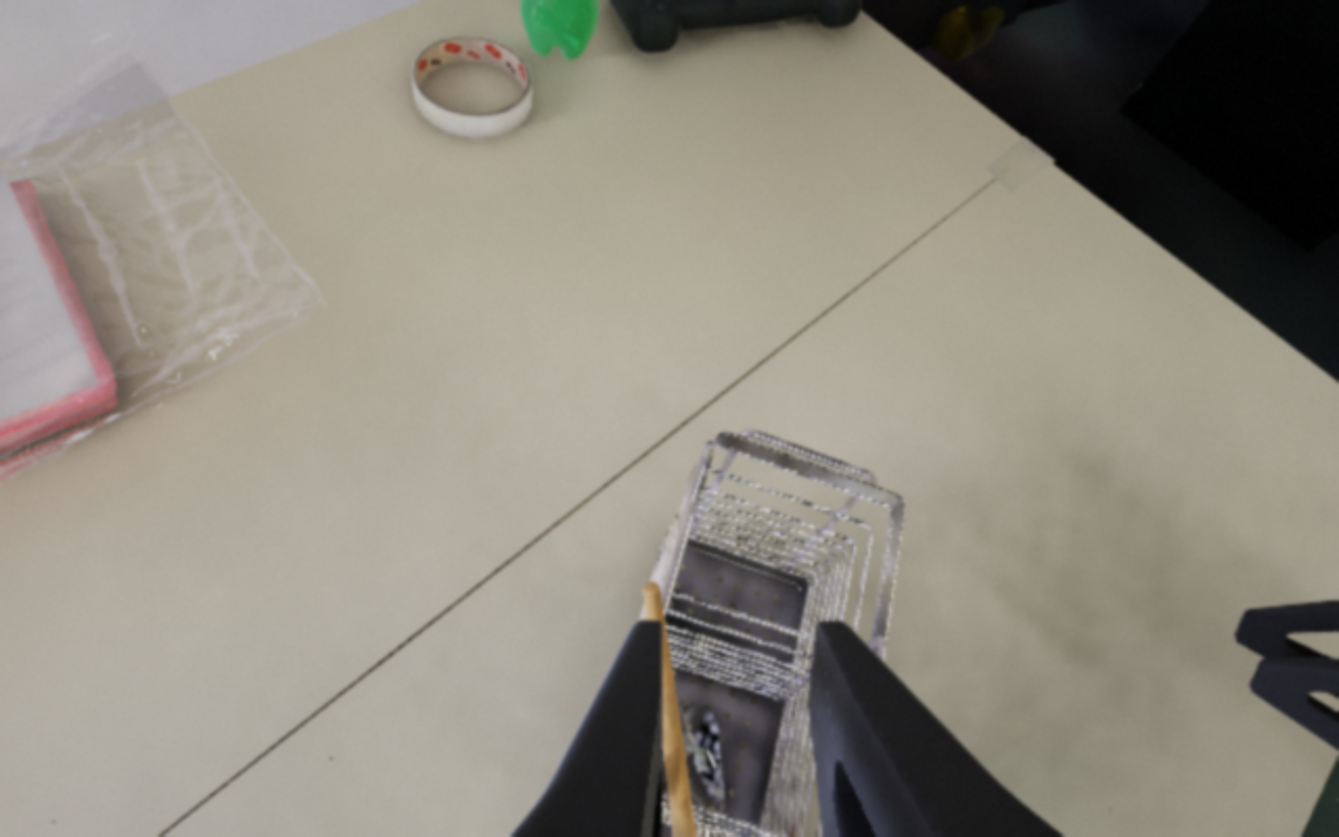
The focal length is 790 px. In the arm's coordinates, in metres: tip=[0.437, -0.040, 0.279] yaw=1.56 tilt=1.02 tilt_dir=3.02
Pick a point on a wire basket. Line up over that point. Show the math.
Wire basket: at (718, 618)
Going straight down, the gripper lands at: (567, 797)
Gap right in the picture ≈ 0.071 m
Gap up in the picture ≈ 0.083 m
Picture right, in the arm's axes = (cos(yaw), sin(yaw)) = (cos(1.56), sin(1.56)) = (0.011, 1.000)
Picture up, in the arm's axes = (-sin(yaw), cos(yaw)) = (-1.000, 0.011)
Move = gap right × picture right + gap up × picture up = 0.071 × (0.011, 1.000) + 0.083 × (-1.000, 0.011) = (-0.082, 0.072) m
New position = tip + move = (0.437, -0.040) + (-0.082, 0.072) = (0.355, 0.032) m
Length of the move = √((-0.082)² + 0.072²) = 0.109 m
Lined up before the move (within 0.02 m)? 0.109 ≥ 0.02, so no
